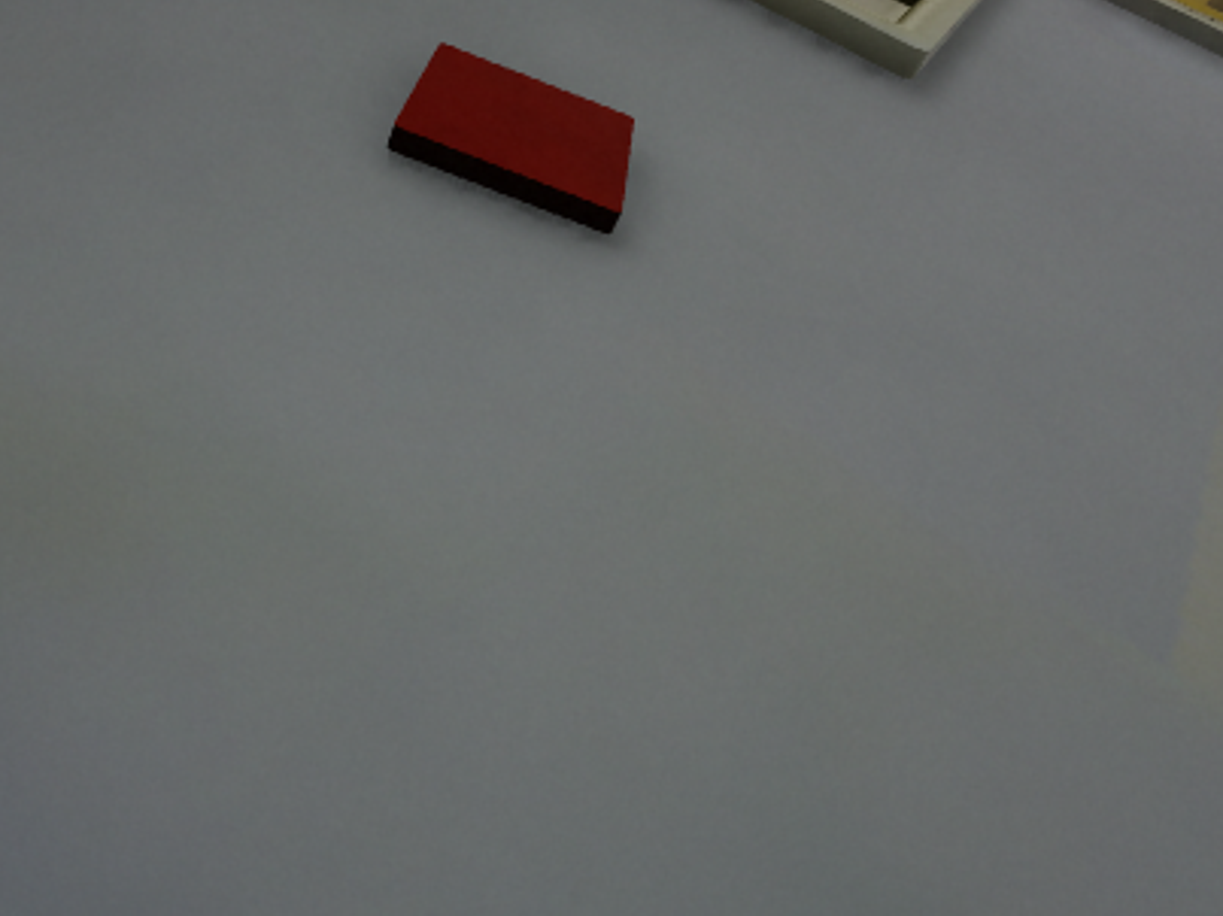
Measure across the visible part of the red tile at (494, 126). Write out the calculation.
Real span ~ 2.5 cm
Edges: (410, 94), (627, 178)
Span in the image = sqrt((627 - 410)**2 + (178 - 94)**2) = 233 px
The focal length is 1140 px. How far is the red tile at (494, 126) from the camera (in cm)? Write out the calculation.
Distance from the camera = focal length * real span / span in the image = 1140 * 2.5 / 233 = 12.2 cm
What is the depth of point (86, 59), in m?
0.11
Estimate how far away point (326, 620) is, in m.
0.07
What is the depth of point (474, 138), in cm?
11.7
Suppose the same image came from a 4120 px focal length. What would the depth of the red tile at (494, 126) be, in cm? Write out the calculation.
Distance from the camera = focal length * real span / span in the image = 4120 * 2.5 / 233 = 44.2 cm
